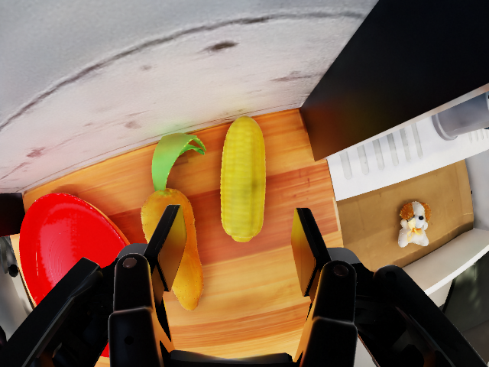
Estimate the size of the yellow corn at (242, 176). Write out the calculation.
True span ≈ 8.9 cm
Edges: (240, 241), (245, 115)
Span in the image = √((245 − 240)² + (241 − 115)²) = 126 px
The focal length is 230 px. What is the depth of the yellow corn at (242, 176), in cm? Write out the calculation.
Distance from the camera = focal length × true span ÷ span in the image = 230 × 8.9 ÷ 126 = 16.2 cm
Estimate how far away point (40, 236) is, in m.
0.18
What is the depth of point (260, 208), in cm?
15.6
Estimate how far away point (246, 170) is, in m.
0.15
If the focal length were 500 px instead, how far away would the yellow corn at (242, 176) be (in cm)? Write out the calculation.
Distance from the camera = focal length × true span ÷ span in the image = 500 × 8.9 ÷ 126 = 35.3 cm
